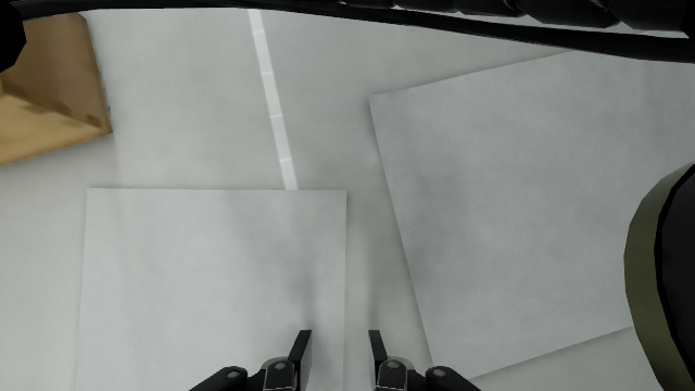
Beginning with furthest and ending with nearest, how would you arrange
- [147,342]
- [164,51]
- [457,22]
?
[164,51]
[147,342]
[457,22]

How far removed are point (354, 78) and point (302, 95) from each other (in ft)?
0.13

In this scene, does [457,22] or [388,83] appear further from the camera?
[388,83]

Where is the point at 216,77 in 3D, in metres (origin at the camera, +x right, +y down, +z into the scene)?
(-0.094, -0.085, 0.190)

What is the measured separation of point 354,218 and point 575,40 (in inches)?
5.37

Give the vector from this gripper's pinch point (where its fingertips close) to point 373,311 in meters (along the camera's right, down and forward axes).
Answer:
(0.022, -0.014, 0.017)

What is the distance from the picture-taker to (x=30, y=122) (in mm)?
150

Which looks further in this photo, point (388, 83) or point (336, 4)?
point (388, 83)

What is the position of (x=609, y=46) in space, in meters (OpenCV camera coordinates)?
(0.071, -0.040, 0.071)

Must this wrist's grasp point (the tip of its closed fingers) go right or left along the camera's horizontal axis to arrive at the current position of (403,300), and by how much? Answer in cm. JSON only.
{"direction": "right", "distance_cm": 4.2}

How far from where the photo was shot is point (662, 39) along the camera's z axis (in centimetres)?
6.5

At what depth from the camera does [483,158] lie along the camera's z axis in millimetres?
185

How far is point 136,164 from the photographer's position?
0.18m

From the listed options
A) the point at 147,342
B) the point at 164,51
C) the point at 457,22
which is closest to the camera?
the point at 457,22

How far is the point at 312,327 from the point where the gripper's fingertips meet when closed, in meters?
0.02

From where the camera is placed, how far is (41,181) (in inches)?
7.18

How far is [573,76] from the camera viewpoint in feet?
0.62

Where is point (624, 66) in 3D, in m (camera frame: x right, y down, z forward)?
(0.201, -0.093, 0.192)

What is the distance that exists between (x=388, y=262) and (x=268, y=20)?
196mm

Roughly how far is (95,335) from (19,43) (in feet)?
0.79

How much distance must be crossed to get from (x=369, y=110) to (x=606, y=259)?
19.0 cm

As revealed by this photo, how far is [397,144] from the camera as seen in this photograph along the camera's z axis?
185 millimetres

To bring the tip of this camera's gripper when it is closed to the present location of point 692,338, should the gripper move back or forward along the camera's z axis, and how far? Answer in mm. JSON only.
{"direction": "back", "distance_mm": 148}

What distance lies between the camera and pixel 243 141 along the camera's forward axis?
0.19 meters

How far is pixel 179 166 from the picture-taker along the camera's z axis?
184 millimetres

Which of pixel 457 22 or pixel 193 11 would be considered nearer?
pixel 457 22
